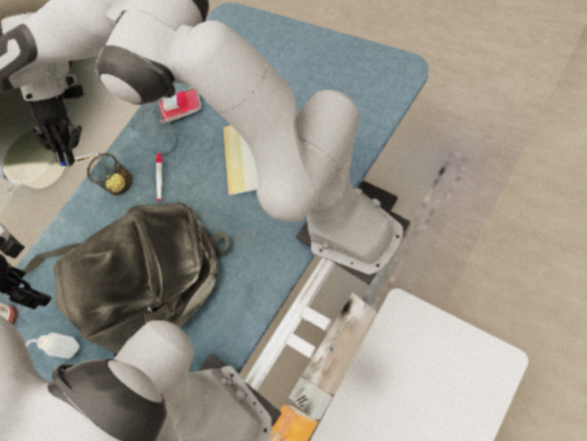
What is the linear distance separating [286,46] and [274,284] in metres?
0.702

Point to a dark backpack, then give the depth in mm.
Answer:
(123,271), 1223 mm

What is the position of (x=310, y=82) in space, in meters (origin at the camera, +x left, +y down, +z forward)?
(-0.046, -0.379, 1.380)

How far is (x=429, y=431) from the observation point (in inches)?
59.89

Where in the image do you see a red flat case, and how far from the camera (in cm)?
(194,100), 143.9 cm

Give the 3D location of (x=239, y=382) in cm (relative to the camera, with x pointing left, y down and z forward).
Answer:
(11.9, 35.0, 110.8)

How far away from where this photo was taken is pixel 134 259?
4.008 ft

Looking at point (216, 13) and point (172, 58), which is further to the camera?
point (216, 13)

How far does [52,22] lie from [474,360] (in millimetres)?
1415

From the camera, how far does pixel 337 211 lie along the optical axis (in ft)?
3.353

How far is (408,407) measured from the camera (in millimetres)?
1556

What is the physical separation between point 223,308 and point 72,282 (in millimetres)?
394

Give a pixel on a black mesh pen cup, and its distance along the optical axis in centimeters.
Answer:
(124, 171), 135.8 centimeters

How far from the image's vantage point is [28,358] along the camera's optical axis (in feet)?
1.715

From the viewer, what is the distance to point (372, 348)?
1.639 m

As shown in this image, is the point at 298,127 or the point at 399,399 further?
the point at 399,399

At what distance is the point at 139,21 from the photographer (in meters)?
0.700

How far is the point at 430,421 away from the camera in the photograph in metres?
1.530

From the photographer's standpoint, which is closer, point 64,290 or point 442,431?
point 64,290

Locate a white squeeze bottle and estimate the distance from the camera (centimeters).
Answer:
(61, 346), 118.8 centimeters

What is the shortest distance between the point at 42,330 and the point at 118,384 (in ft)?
3.157
